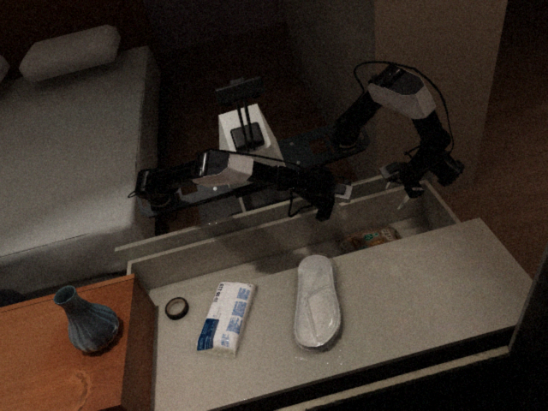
Input: If I'm looking through this camera, how far away is the ribbed vase at pixel [81, 315]?
1. 499 mm 2. 851 mm
Output: 2. 851 mm
Input: Would point [217, 128] be farther from the viewpoint than the black tape roll at pixel [184, 300]?
1. Yes 2. No
Output: 1. Yes
Input: From the camera's point of view, which is nearer: the white slipper at pixel [313, 329] or point [302, 151]?
1. point [302, 151] 2. the white slipper at pixel [313, 329]
Output: 2. the white slipper at pixel [313, 329]
Input: Depth reading at point [282, 380]?
1. 1585 mm 2. 550 mm 3. 934 mm
Output: 3. 934 mm
